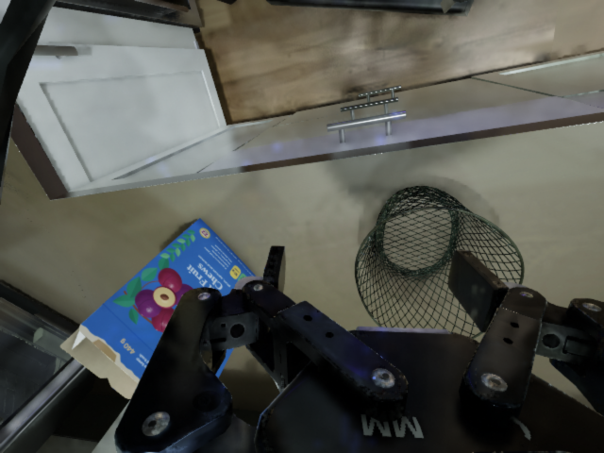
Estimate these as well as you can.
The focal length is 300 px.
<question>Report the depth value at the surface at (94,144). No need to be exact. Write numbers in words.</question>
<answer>twenty-seven inches</answer>
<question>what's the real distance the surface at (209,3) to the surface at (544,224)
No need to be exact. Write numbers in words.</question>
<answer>fifty-two inches</answer>
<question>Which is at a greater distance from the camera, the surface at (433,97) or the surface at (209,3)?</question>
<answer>the surface at (209,3)</answer>
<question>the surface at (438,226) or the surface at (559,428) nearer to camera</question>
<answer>the surface at (559,428)</answer>
